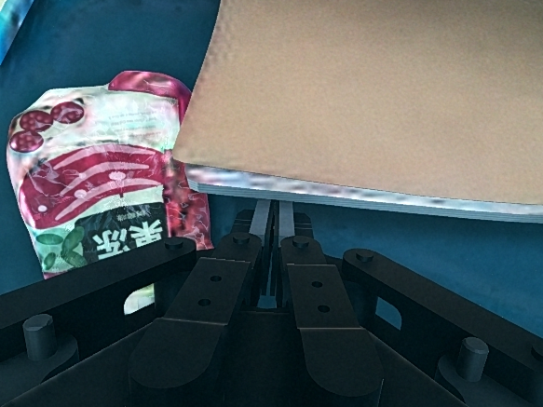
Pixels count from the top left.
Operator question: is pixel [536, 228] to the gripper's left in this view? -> nope
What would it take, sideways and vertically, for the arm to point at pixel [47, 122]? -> left 0.105 metres and up 0.035 metres
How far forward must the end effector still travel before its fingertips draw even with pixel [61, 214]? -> 0.032 metres
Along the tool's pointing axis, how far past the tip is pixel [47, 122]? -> 0.045 metres
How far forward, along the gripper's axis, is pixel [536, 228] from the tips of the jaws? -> 0.058 metres
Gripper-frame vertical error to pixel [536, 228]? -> down 0.027 metres
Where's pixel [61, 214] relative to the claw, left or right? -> left
